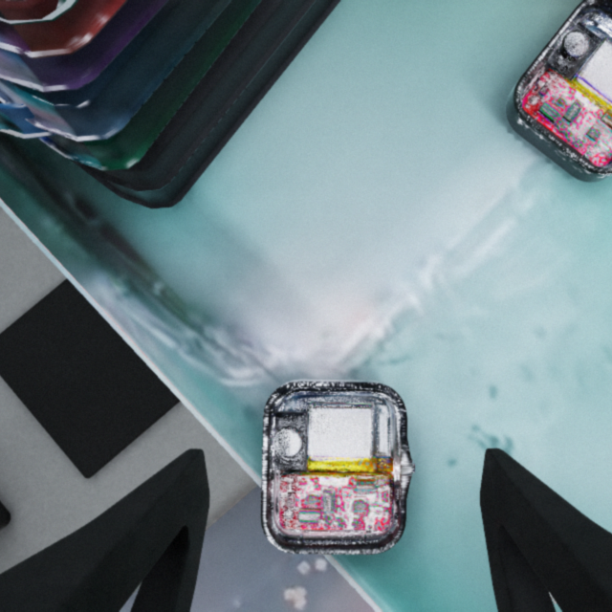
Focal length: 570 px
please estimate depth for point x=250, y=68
0.149 m
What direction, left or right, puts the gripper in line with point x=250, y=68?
left
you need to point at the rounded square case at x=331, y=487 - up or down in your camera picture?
down
